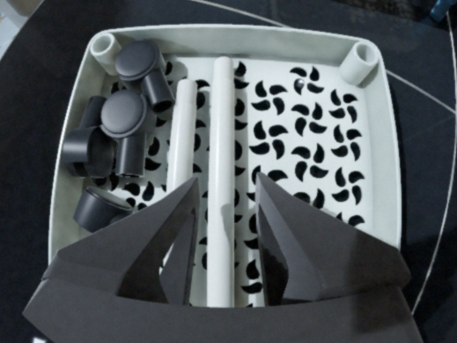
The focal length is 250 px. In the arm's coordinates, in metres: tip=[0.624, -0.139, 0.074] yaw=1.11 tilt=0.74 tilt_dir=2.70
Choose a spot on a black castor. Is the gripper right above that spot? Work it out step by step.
Black castor: pixel (85, 159)
Spot straight below the gripper: (228, 189)
Error right in the picture ≈ -0.078 m
Error up in the picture ≈ 0.013 m
Picture right, in the arm's axes = (cos(yaw), sin(yaw)) = (cos(1.11), sin(1.11)) = (0.445, 0.896)
Picture up, in the arm's axes = (-sin(yaw), cos(yaw)) = (-0.896, 0.445)
Move = error right × picture right + error up × picture up = -0.078 × (0.445, 0.896) + 0.013 × (-0.896, 0.445) = (-0.046, -0.064) m
Target = tip + move = (0.624, -0.139) + (-0.046, -0.064) = (0.578, -0.203) m
Length of the move = √((-0.046)² + (-0.064)²) = 0.079 m
Lined up (within 0.02 m)? 0.079 ≥ 0.02, so no
